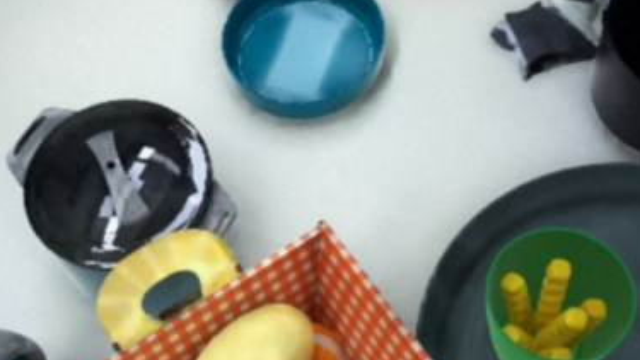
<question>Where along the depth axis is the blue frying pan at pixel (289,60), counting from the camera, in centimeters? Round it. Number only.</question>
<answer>74</answer>
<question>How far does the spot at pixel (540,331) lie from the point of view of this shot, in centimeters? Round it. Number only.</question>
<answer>62</answer>
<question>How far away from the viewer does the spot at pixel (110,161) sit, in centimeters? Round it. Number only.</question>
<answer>60</answer>
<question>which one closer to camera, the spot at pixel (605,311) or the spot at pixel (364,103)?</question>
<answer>spot at pixel (605,311)</answer>
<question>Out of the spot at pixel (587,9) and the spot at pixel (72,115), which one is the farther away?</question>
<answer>spot at pixel (587,9)</answer>
